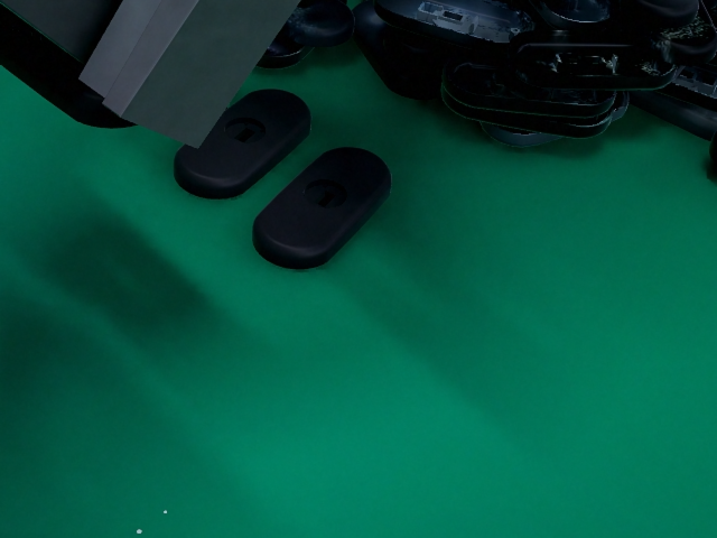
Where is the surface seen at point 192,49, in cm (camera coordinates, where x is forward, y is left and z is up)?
(19.6, 2.7, 3.5)

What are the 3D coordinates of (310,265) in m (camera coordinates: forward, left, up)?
(0.280, 0.011, 0.001)

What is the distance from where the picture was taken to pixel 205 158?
297mm

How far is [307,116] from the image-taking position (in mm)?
315

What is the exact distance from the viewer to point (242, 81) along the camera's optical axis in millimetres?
211

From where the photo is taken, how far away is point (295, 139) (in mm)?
310

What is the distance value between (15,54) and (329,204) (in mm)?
94

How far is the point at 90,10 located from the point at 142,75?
0.058 feet

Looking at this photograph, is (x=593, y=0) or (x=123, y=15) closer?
(x=123, y=15)

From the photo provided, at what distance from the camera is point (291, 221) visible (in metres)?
0.284

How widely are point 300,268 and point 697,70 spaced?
0.138 metres

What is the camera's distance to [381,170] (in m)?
0.301

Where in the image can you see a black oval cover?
[279,119]

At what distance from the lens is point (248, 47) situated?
0.676 ft

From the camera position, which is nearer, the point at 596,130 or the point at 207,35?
the point at 207,35

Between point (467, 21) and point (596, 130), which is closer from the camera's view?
point (596, 130)

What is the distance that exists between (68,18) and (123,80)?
0.58 inches

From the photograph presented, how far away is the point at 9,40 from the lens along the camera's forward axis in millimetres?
221
